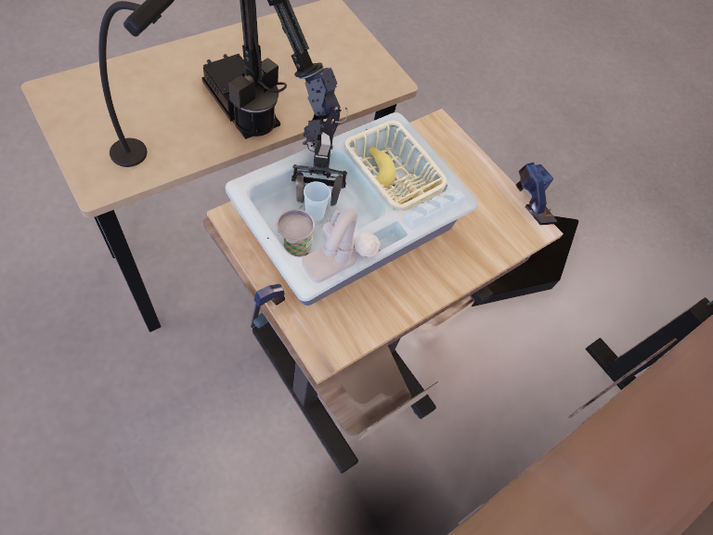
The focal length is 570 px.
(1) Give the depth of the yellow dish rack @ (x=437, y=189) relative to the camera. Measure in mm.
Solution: The depth is 1054 millimetres.
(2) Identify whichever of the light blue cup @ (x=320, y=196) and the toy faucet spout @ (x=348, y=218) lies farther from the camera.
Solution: The light blue cup, it's more distant.
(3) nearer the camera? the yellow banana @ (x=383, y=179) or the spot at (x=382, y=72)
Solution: The yellow banana @ (x=383, y=179), I think.
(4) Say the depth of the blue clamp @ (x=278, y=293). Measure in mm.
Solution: That's 972 millimetres.
